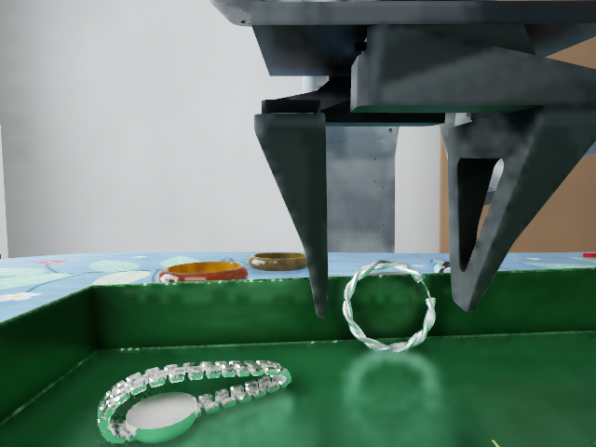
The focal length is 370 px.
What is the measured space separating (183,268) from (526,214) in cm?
28.2

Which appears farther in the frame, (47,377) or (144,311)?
(144,311)

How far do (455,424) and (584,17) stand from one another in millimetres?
120

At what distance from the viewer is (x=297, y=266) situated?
0.410m

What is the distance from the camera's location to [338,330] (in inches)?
7.13

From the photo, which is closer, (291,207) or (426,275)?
(291,207)

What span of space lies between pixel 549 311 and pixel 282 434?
148 mm

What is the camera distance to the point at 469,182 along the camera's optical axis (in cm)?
15.8

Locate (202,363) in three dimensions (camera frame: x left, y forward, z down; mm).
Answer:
(32, 126, 47)

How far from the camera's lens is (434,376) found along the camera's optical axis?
0.143 meters

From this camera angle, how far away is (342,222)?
0.772m

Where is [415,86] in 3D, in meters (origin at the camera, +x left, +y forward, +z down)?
(-0.033, 0.105, -0.039)

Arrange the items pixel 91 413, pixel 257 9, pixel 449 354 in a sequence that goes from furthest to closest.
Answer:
pixel 449 354
pixel 91 413
pixel 257 9

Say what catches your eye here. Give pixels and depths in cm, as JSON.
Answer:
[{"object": "twisted silver hoop", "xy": [418, 340], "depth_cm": 16.7}, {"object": "silver wristwatch", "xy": [168, 421], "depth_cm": 10.9}, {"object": "brown bangle", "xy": [296, 263], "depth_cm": 40.9}]

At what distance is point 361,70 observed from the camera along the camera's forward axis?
10.6 centimetres

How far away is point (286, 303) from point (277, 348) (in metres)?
0.021

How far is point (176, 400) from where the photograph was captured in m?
0.120

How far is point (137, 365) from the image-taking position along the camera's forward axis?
0.161 metres
